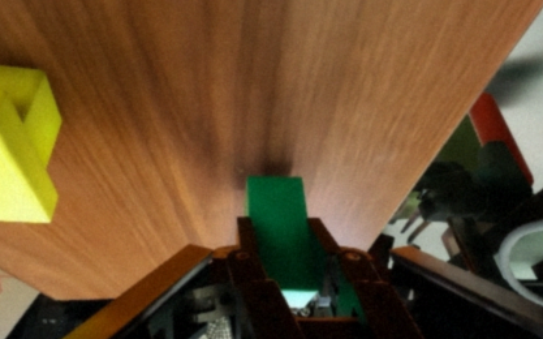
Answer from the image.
Operator: What is the distance between the camera and pixel x=94, y=61?
a: 121 millimetres
b: 241 millimetres
c: 61 millimetres
Robot: a
Operator: Give me the depth of pixel x=182, y=192.
a: 85 millimetres
b: 199 millimetres
c: 130 millimetres
Robot: b
Operator: Do you think pixel x=63, y=231 or pixel x=263, y=72 is closer to the camera?
a: pixel x=263, y=72
b: pixel x=63, y=231
Robot: a
Operator: Work out how far pixel x=180, y=17 is from the camera's viewpoint.
a: 77 millimetres
b: 170 millimetres
c: 51 millimetres
d: 114 millimetres
Robot: d
Operator: Calculate the distance from pixel x=180, y=17 to pixel x=63, y=231.
a: 23 millimetres
b: 192 millimetres
c: 47 millimetres
d: 95 millimetres
Robot: b
Operator: From the camera's point of view, which is nearer: pixel x=111, y=280 or pixel x=141, y=330?
a: pixel x=111, y=280
b: pixel x=141, y=330
Robot: b
Operator: Tell me the distance between pixel x=111, y=280 and pixel x=141, y=330.
a: 520 millimetres
b: 279 millimetres
Robot: b
Operator: Measure how far pixel x=94, y=61 and pixel x=263, y=72 are from each other.
a: 116 millimetres
b: 66 millimetres
Robot: b
